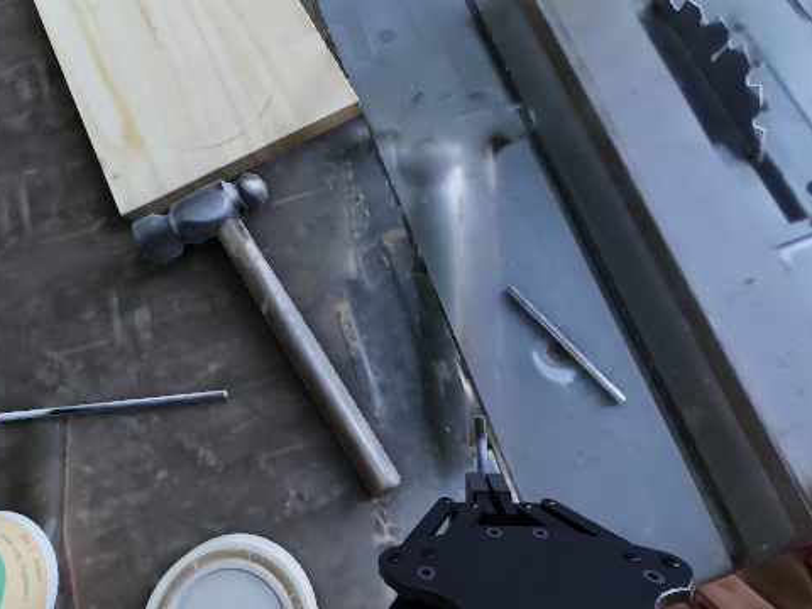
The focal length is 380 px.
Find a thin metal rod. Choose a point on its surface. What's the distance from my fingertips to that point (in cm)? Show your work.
Where the fingertips would meet: pixel (481, 486), depth: about 18.2 cm
Thin metal rod: pixel (521, 300), depth: about 28.0 cm
Forward = object depth - fingertip depth = 28.0 - 18.2 = 9.8 cm
Right of the fingertips: about 5.4 cm
Down from the fingertips: about -8.9 cm
Distance = sqrt(forward^2 + right^2 + down^2) = sqrt(9.8^2 + 5.4^2 + (-8.9)^2) = 14.3 cm
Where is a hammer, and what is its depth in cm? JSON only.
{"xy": [202, 212], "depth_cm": 27.9}
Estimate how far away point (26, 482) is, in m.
0.275
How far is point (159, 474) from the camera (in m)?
0.273
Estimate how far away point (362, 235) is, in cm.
30.5
